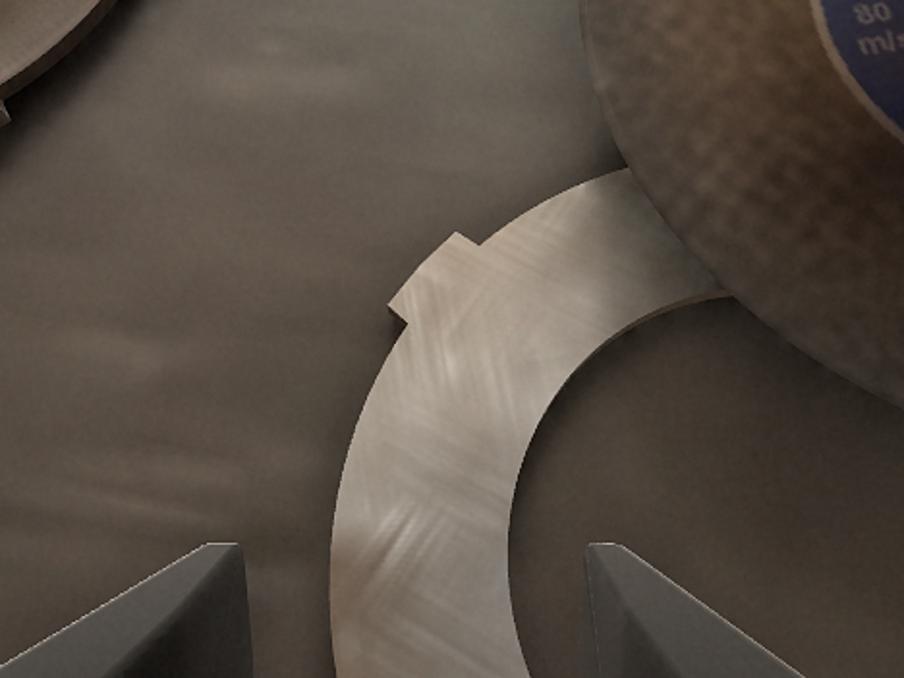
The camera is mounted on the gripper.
Q: The gripper needs to line up with the point at <449, 458>; what side-to-side move does that take?
A: Looks like 0.003 m right.
Q: The point at <184, 20> is the target. How far do I shift sideways and vertically to align?
A: You'd go 0.032 m left and 0.040 m up.
Q: What lateral and vertical jog brings the TCP onto the line toward the point at <657, 165>?
A: Slide 0.023 m right and 0.030 m up.
Q: How far does the arm still need to advance before the fingertips are even with the point at <449, 458>?
A: Approximately 0.024 m.
Q: How far forward until the jaws are level with the point at <184, 20>?
A: Roughly 0.067 m ahead of the tips.
